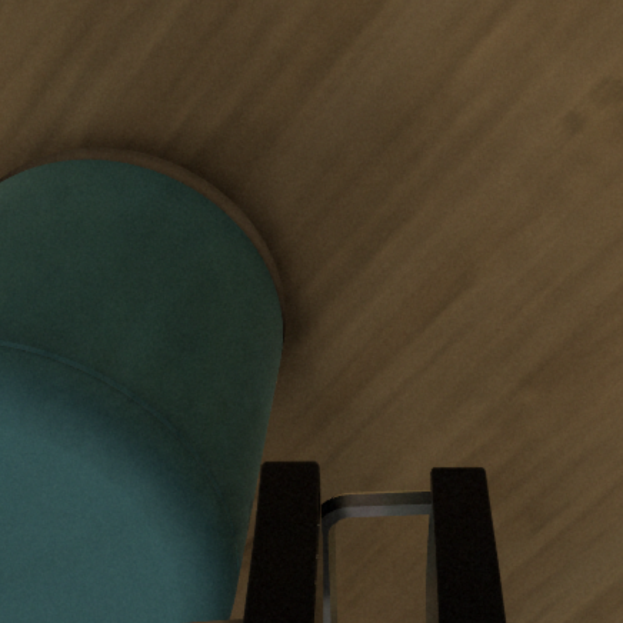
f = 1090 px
For the surface at (600, 33) versus the surface at (610, 503), closer to the camera is the surface at (600, 33).
For the surface at (26, 12) versus the surface at (162, 490), closer to the camera is the surface at (162, 490).
For the surface at (116, 492) versus the surface at (376, 167), closer to the camera is the surface at (116, 492).
The z-distance from the camera to the surface at (415, 180) is 27.5 centimetres.
The surface at (376, 167) and the surface at (600, 33) sit about 6.2 centimetres from each other.
